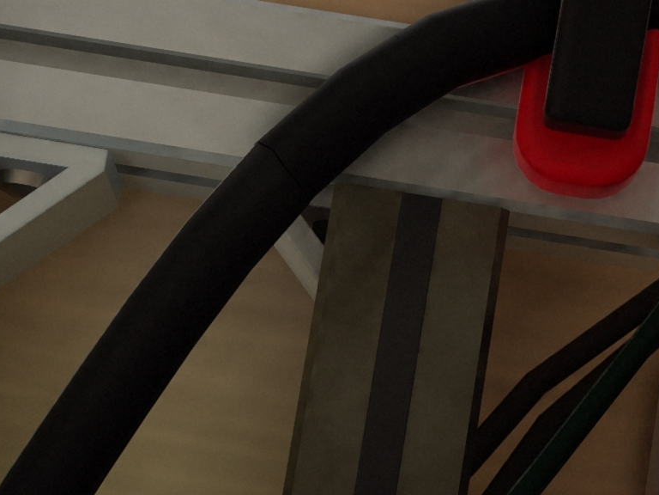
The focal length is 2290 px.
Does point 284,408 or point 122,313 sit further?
point 284,408

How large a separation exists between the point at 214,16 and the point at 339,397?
0.288 ft

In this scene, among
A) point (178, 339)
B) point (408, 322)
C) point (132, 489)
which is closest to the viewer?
point (178, 339)

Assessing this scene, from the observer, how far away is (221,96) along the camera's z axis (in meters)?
0.495

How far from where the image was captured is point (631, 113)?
1.537ft

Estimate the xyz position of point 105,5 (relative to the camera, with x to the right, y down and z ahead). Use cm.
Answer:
(-4.9, -5.3, 50.0)

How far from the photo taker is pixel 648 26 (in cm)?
48.1

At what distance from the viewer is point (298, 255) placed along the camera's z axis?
1.620ft

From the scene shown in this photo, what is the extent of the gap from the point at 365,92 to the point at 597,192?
0.055m

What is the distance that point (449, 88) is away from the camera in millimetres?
475

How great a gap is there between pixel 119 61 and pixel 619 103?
0.114 meters

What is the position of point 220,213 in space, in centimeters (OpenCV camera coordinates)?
(-2.2, -0.7, 45.8)

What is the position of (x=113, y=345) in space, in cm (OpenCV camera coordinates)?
(-4.2, 1.9, 45.0)

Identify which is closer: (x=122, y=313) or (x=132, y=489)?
(x=122, y=313)

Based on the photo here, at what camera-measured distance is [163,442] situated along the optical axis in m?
0.516

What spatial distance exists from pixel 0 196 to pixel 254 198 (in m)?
0.093

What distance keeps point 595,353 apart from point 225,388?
84 millimetres

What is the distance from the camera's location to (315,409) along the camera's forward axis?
479 mm

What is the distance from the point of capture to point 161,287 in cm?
45.4

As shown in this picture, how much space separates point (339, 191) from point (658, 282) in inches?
2.97

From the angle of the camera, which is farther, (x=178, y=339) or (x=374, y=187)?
(x=374, y=187)

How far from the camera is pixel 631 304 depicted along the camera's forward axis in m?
0.504

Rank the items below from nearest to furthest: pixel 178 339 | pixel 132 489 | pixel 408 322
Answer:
1. pixel 178 339
2. pixel 408 322
3. pixel 132 489
